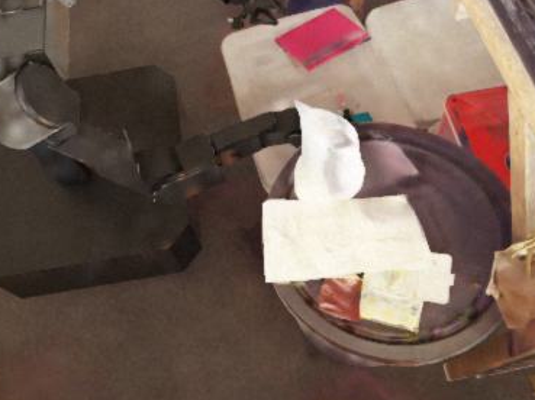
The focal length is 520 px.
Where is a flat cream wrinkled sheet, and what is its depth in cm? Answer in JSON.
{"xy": [318, 254], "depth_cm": 98.1}
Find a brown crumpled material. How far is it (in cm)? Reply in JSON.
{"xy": [506, 278], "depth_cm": 87.0}
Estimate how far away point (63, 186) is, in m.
1.457
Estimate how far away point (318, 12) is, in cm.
154.7
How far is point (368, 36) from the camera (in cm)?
144.7
